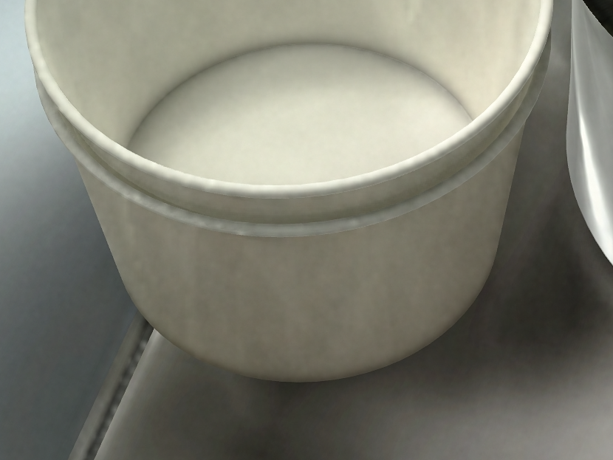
Q: What depth does the camera see the spot at pixel [425, 198] at (cm)? Format: JSON
A: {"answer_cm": 71.2}
Q: What depth does the camera see the white tub at [260, 326] at (cm)? Format: JSON
A: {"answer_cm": 75.6}
Q: What depth does the camera see the spot at pixel [126, 100] at (cm)? Format: JSON
A: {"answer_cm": 80.8}
Q: What depth does the camera see the spot at pixel [33, 2] at (cm)? Format: JSON
A: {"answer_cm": 74.1}
Q: What depth does the camera see the spot at pixel [504, 161] at (cm)? Format: JSON
A: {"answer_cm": 74.3}
Q: What depth does the camera see the spot at pixel [258, 167] at (cm)? Format: JSON
A: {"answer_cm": 80.3}
Q: Looking at this photo, what's the depth of the spot at pixel [442, 236] (cm)? Format: JSON
A: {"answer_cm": 74.0}
